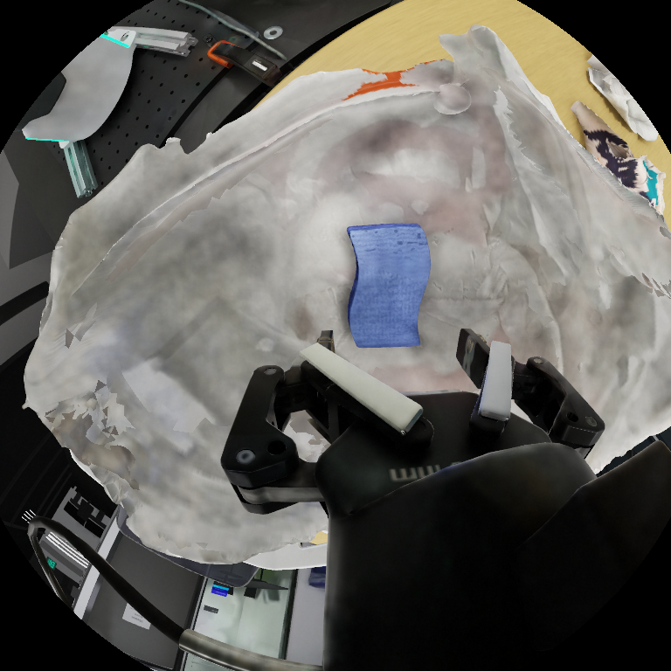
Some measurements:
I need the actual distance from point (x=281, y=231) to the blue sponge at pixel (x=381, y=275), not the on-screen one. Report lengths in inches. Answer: They're about 3.7in apart.
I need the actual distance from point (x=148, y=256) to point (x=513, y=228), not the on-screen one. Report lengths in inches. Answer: They're about 11.1in apart.
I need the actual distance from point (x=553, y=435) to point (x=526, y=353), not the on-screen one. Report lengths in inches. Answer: They're about 7.4in apart.
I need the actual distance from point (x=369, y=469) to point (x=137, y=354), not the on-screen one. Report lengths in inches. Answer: They're about 4.5in apart.
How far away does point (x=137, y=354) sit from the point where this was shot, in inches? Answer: It's 4.0in away.
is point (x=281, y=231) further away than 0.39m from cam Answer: No.
